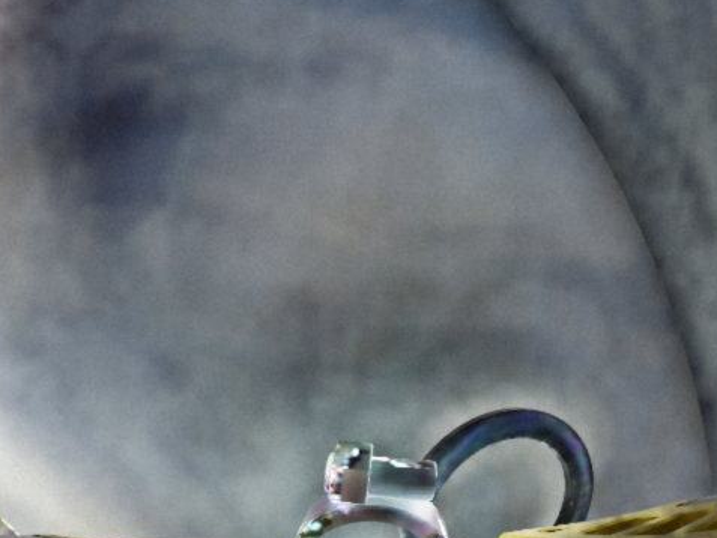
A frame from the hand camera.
- lens-to-spot at (108, 504) distance: 0.071 m.
- closer one (the chrome seat collar located at (385, 481), the spot at (206, 48)): The chrome seat collar located at (385, 481).
- sensor-to-black ring located at (514, 424) distance: 0.078 m.
- depth of the spot at (454, 145): 0.090 m.
- distance the black ring located at (514, 424) to the spot at (591, 257): 0.043 m.
- the spot at (591, 257) camera range: 0.089 m.
